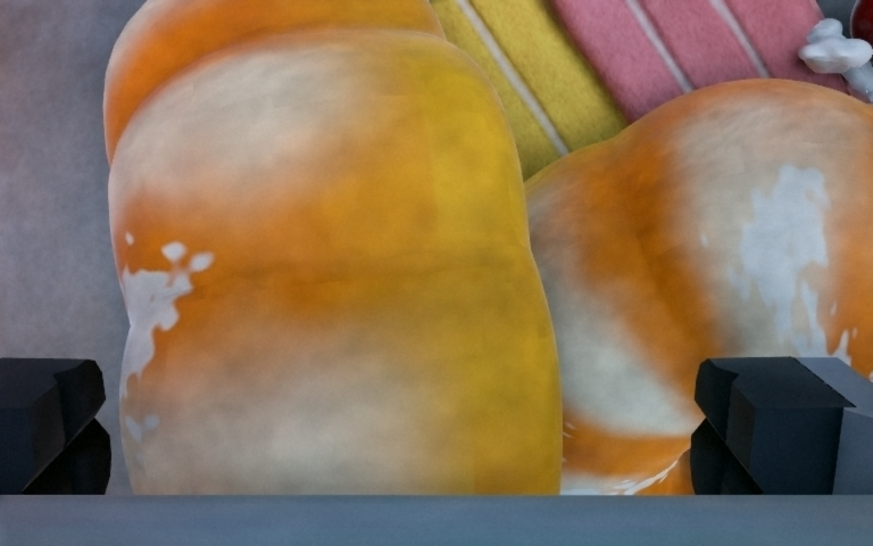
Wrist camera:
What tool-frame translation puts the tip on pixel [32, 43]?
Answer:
Left: 55 millimeters, then up: 43 millimeters, then forward: 34 millimeters
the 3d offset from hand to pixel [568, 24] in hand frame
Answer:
Right: 26 millimeters, then up: 47 millimeters, then forward: 50 millimeters
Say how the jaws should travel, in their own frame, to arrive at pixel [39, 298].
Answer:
Left: 62 millimeters, then up: 2 millimeters, then forward: 41 millimeters
